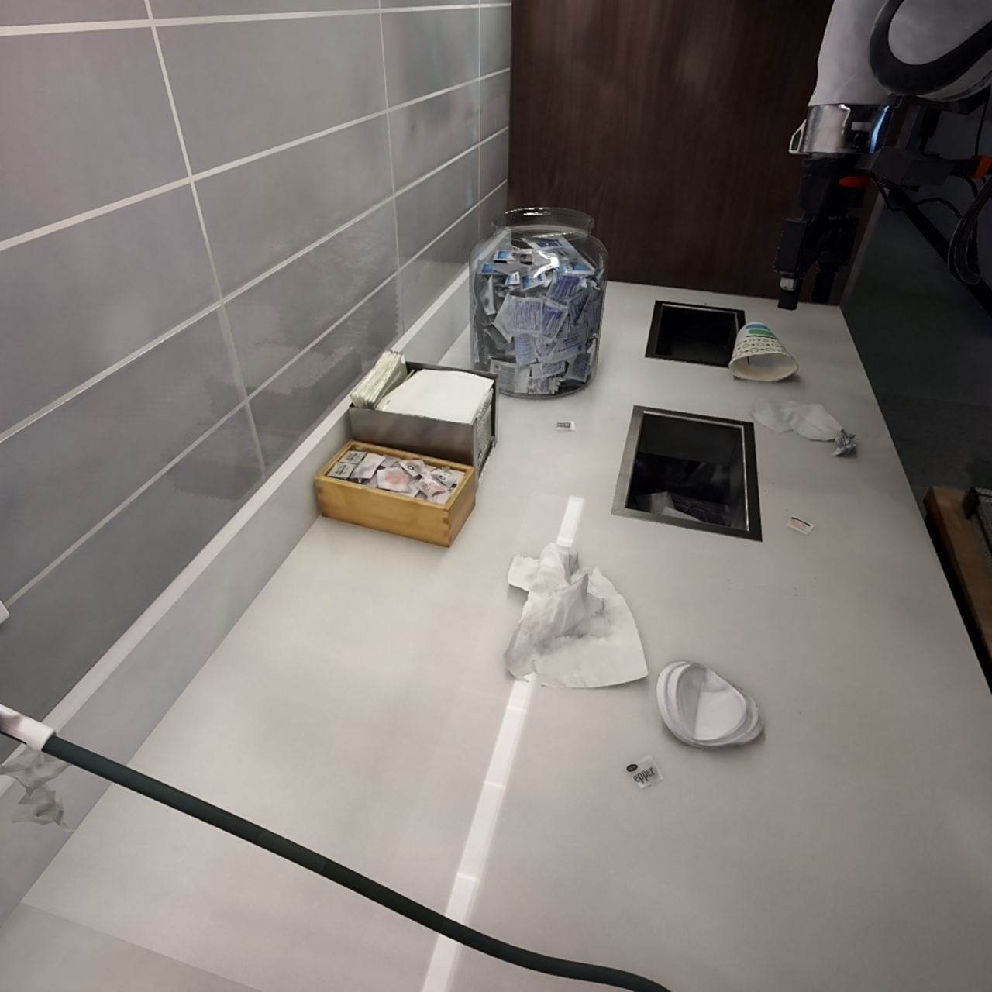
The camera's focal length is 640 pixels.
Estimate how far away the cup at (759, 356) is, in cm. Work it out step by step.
Actual size: about 9.7 cm
Opposite edges: (737, 376), (778, 341)
Size in pixels = sqrt((778 - 737)^2 + (376 - 341)^2) = 54 px
Distance = focal length * actual size / size in pixels = 640 * 9.7 / 54 = 115.0 cm
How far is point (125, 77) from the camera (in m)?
0.448
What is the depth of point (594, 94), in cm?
128.1
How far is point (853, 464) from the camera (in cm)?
92.4
